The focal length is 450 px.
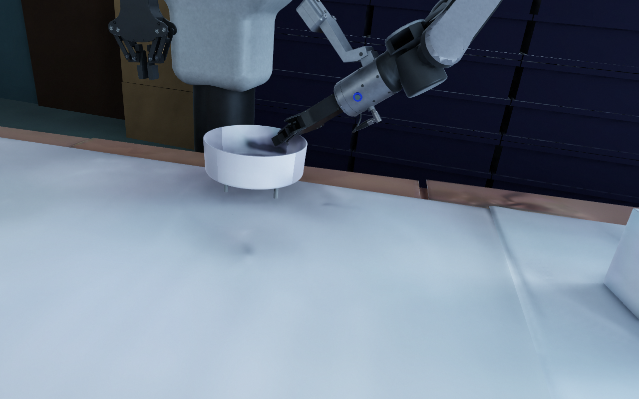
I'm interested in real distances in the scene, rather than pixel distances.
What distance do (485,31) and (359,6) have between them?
0.494m

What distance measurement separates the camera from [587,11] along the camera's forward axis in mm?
1587

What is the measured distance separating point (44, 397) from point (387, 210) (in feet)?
1.596

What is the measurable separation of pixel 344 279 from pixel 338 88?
0.954ft

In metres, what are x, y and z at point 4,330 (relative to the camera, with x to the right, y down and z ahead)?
(-0.271, 0.113, 0.385)

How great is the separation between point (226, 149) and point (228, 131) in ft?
0.096

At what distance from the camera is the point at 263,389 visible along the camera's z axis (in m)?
0.351

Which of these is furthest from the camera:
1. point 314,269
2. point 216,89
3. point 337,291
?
point 216,89

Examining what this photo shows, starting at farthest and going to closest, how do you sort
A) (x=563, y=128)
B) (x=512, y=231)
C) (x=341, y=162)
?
1. (x=341, y=162)
2. (x=563, y=128)
3. (x=512, y=231)

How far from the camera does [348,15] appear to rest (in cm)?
179.3

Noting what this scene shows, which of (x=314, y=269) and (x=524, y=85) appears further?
(x=524, y=85)

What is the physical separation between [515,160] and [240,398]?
1758mm

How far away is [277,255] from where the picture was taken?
537 millimetres

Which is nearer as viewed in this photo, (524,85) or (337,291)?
(337,291)

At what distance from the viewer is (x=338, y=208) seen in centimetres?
67.4

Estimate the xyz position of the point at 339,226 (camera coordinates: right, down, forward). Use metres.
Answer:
(0.028, 0.038, 0.620)

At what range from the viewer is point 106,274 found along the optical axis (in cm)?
47.1

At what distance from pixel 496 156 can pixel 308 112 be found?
1.466 meters

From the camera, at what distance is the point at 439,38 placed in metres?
0.561

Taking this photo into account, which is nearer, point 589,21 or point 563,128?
point 589,21

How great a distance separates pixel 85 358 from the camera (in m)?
0.364

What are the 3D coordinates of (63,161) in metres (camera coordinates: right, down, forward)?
(-0.429, -0.063, 0.749)

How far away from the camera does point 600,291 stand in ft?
1.729
